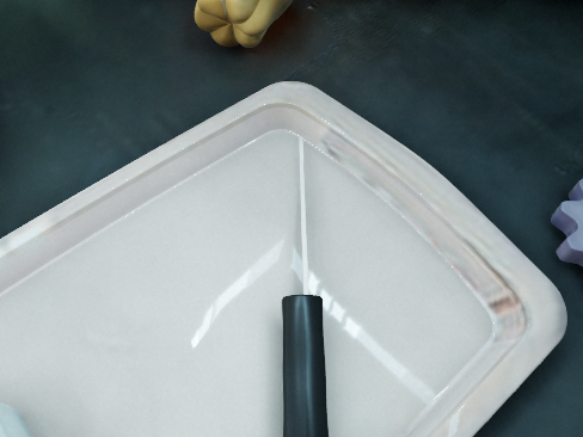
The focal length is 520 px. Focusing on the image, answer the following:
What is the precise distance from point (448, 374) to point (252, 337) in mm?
65

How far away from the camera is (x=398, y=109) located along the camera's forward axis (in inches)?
9.24

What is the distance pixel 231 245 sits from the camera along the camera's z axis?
0.193m

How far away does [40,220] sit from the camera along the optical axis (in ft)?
0.612

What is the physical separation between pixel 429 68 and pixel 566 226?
9.7 cm

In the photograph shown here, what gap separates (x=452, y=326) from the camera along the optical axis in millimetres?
178

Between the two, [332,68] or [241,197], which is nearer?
[241,197]

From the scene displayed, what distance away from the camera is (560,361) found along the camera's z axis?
0.571 ft

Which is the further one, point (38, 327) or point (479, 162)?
point (479, 162)

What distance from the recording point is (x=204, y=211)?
201 millimetres

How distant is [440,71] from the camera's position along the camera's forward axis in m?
0.248

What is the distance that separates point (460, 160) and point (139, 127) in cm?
13.7

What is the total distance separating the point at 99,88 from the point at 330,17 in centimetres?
11.9

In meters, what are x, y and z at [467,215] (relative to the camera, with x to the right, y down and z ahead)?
(0.063, -0.001, 0.189)

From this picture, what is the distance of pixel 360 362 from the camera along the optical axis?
17.0 centimetres

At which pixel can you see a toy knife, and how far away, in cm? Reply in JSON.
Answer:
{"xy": [307, 420], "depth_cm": 14.2}

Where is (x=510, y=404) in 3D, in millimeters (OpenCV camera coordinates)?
(70, 59, 166)

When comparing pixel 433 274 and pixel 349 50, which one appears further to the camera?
pixel 349 50
